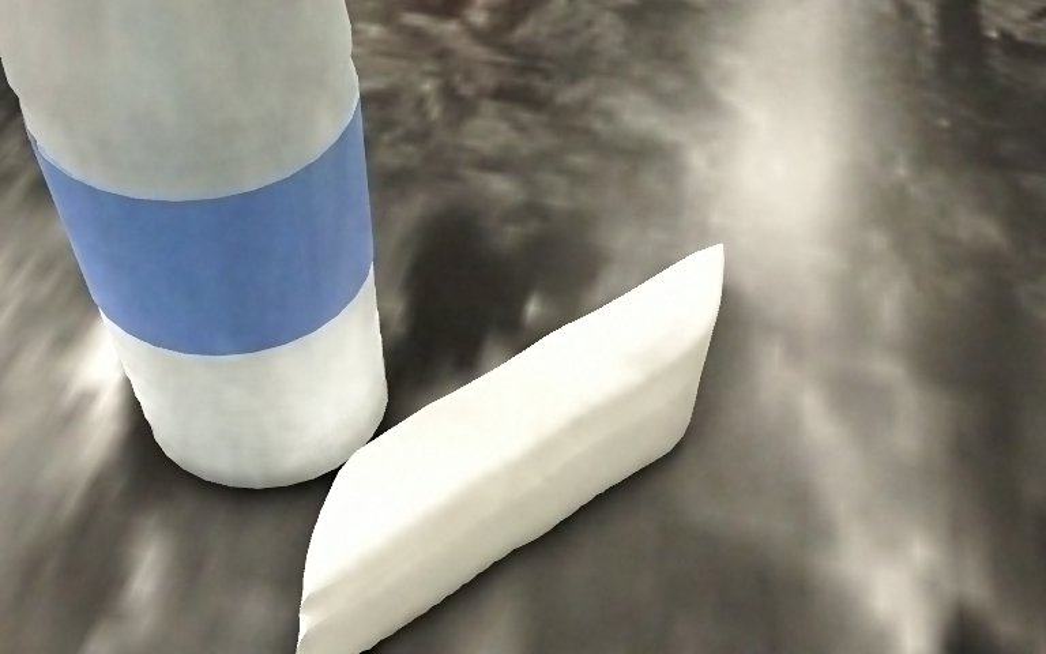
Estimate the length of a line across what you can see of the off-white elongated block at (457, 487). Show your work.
Physical size ≈ 13.6 cm
Opposite edges: (303, 589), (716, 317)
Apparent size = √((716 - 303)² + (589 - 317)²) = 495 px
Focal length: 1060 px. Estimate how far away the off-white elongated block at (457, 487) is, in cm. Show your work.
Distance from the camera = focal length × physical size / apparent size = 1060 × 13.6 / 495 = 29.1 cm
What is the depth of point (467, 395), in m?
0.29
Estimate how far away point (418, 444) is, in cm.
27.5
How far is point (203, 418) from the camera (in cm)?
26.5
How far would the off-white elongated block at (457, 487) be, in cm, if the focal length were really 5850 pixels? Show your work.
Distance from the camera = focal length × physical size / apparent size = 5850 × 13.6 / 495 = 160.7 cm
